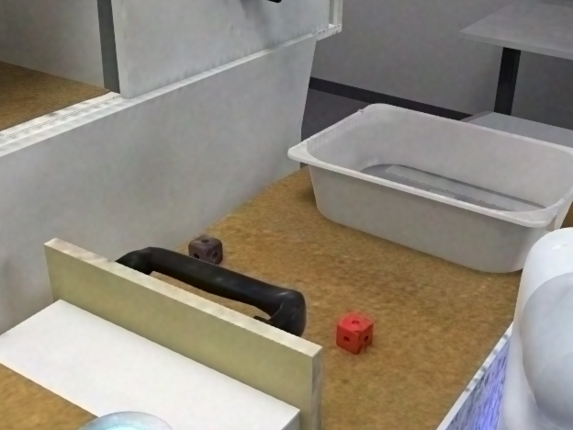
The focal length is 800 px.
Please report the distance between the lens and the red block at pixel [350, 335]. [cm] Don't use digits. ninety-five centimetres
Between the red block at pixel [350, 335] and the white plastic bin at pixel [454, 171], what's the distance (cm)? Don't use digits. fifty-three centimetres
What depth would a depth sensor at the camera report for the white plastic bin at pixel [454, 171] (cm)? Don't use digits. one hundred thirty-eight centimetres
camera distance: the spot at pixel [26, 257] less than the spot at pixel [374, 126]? yes
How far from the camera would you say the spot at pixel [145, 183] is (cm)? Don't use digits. one hundred seven centimetres
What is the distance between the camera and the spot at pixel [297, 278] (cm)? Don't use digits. one hundred eleven centimetres
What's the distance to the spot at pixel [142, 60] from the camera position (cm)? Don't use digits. one hundred two centimetres
